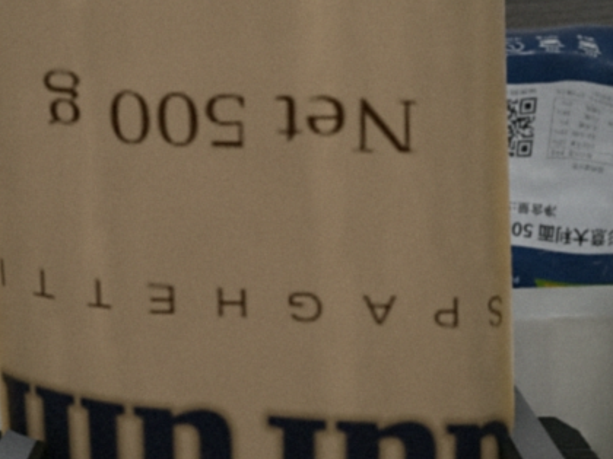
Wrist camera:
distance camera the point at [574, 378]
In inches, please. Return JSON.
Answer:
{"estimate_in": 7.3}
Which is closer to the camera if you compare the point at [515, 163] and the point at [453, 402]? Return JSON.
Answer:
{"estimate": "point at [453, 402]"}
Need depth of the point at [194, 229] from the camera. In inches, please. Return JSON.
Answer:
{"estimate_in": 4.6}
